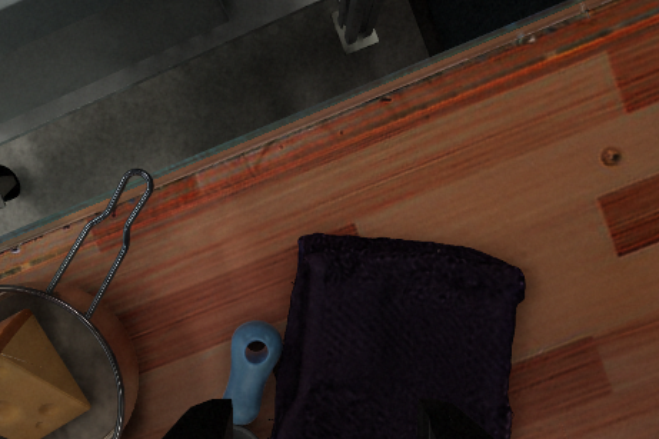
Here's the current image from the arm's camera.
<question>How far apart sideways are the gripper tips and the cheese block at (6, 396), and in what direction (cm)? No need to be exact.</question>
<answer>left 14 cm</answer>
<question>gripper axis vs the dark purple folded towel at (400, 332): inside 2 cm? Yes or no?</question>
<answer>no</answer>
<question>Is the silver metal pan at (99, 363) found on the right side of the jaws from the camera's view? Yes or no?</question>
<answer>no</answer>
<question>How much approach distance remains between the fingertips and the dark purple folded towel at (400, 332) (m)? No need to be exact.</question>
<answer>0.08 m</answer>
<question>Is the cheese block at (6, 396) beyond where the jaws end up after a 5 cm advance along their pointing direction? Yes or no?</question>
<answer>yes</answer>
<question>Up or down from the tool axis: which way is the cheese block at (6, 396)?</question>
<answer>down</answer>
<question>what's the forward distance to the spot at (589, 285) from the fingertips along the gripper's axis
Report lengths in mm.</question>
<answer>87 mm</answer>
